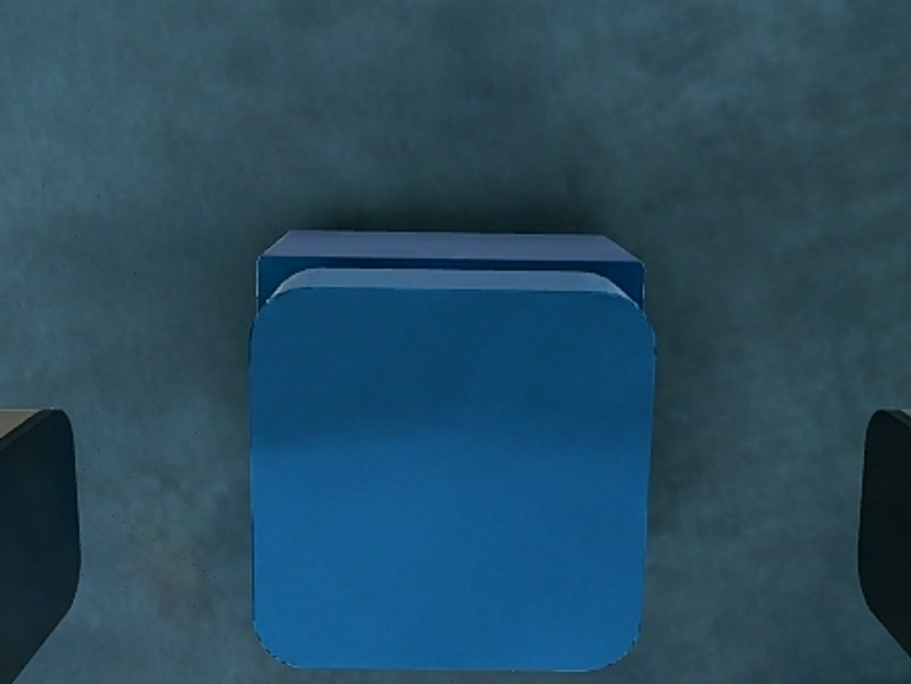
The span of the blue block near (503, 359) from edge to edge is 6cm.
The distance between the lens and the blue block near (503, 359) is 15cm.
